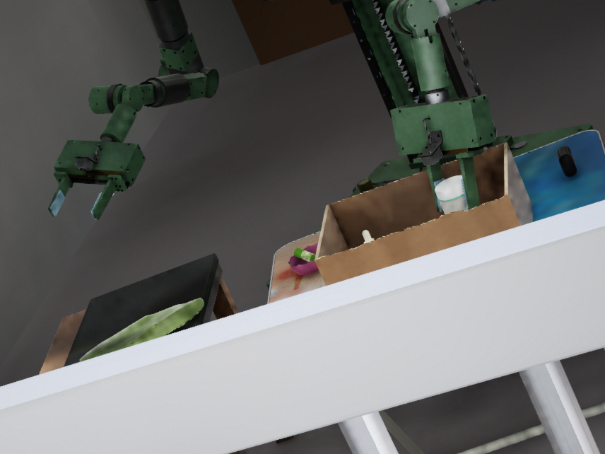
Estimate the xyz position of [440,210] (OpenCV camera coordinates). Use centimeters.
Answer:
(20.7, -2.5, 284.8)

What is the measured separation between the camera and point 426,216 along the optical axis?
2.960 m

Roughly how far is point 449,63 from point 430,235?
1.065 m

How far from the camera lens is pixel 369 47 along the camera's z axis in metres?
3.702

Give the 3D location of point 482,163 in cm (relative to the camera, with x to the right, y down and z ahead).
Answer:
(27.6, -9.8, 291.7)

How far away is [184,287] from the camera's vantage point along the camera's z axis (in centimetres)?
340.8

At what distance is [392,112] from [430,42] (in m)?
0.119

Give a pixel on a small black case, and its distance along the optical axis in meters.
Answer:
[566, 158], 2.954 meters

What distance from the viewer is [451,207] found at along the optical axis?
9.243ft

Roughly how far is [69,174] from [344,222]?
776 millimetres

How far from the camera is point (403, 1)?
2.817 m

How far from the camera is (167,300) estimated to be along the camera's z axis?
3.380 metres

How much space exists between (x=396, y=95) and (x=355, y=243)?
819 millimetres

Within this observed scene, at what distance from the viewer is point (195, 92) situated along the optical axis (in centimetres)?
388.3

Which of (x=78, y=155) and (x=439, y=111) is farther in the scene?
(x=78, y=155)

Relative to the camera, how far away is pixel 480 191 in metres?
2.935

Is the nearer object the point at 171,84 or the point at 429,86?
the point at 429,86

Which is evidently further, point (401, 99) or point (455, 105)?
point (401, 99)
